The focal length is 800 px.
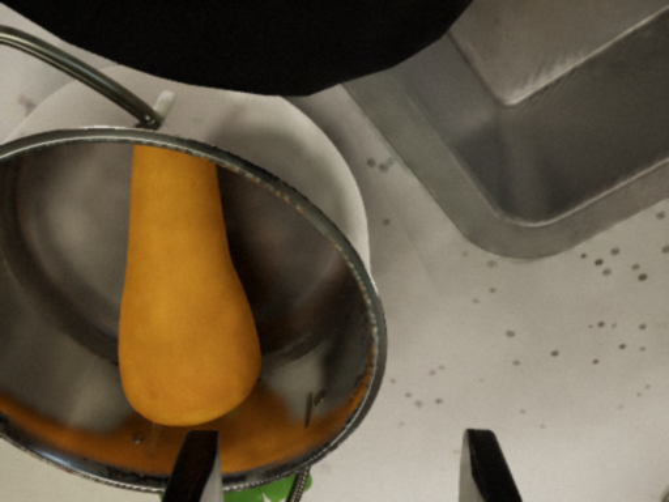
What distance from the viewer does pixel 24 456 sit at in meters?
1.22

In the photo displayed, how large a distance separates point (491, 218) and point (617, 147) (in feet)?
0.15

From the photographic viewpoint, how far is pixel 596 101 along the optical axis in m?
0.28

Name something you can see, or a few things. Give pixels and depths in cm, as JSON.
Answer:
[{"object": "toy carrot", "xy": [187, 370], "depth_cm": 23.8}]

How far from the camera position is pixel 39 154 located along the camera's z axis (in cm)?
25.1

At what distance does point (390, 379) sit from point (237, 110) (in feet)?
0.45

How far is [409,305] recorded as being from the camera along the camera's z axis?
283mm

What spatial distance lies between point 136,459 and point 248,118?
0.396ft

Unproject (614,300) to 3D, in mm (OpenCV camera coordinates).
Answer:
(97, 17, 278)

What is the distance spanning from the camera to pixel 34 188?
0.26 meters

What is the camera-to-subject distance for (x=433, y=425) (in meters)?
0.32

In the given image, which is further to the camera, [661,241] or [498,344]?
[498,344]

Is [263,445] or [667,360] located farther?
[667,360]

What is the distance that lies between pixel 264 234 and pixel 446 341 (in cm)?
7.9

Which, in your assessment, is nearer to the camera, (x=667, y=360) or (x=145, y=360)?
(x=145, y=360)

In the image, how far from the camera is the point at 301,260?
272 mm

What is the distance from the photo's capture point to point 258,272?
276mm

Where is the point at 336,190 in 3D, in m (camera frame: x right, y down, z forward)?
(0.001, -0.016, 0.216)
